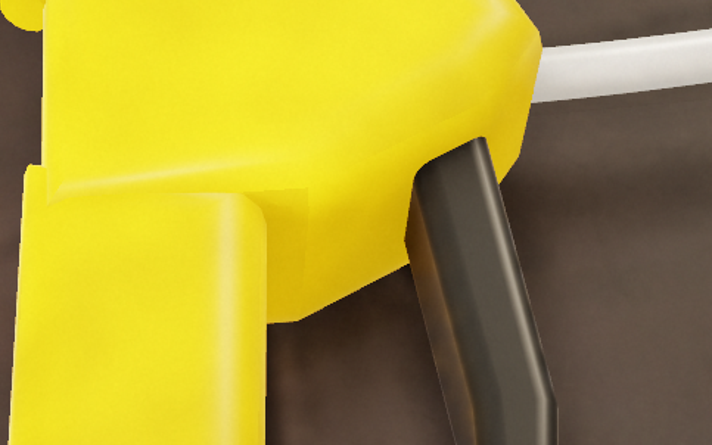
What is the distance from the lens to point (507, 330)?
19.5 centimetres

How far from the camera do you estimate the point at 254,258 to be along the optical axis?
0.195 meters

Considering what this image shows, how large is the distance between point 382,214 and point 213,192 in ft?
0.078

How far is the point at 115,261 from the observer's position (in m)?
0.191

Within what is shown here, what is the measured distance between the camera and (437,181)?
20.8cm

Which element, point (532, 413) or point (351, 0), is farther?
point (351, 0)

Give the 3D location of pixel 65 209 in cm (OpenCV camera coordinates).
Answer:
(-3.2, -0.1, 19.5)

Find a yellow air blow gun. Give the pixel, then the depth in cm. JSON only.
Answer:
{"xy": [229, 168], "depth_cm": 19.8}

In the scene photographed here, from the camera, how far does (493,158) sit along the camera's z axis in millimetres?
222

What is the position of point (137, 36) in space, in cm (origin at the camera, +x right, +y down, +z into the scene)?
(-2.5, -2.2, 20.8)

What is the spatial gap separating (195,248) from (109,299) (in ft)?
0.037

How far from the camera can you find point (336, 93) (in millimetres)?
205

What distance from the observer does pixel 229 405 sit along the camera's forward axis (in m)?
0.181

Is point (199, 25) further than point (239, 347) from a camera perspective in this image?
Yes

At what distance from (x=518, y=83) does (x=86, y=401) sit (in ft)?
0.225

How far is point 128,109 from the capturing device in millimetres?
201
